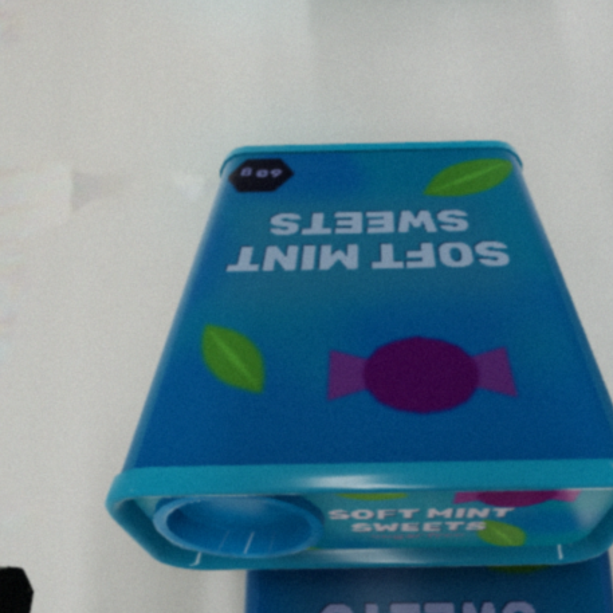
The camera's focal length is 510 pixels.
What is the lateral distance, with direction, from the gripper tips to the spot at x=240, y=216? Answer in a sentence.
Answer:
Centering the tool tip on the spot at x=240, y=216 calls for a sideways translation of 0.032 meters to the left.
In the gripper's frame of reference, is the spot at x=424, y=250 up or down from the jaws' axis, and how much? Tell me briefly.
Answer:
It's 0.027 meters up.
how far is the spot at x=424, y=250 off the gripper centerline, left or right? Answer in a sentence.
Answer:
The arm's lateral step to align the jaws with the spot at x=424, y=250 is 0.010 meters to the right.
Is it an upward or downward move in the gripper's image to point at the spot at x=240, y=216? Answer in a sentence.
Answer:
In the wrist camera frame, the gripper points at the spot at x=240, y=216 by going up.
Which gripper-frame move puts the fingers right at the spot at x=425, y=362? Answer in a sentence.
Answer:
To land the fingertips on the spot at x=425, y=362, translate the gripper 0.008 meters to the right, 0.016 meters up and 0.013 meters forward.
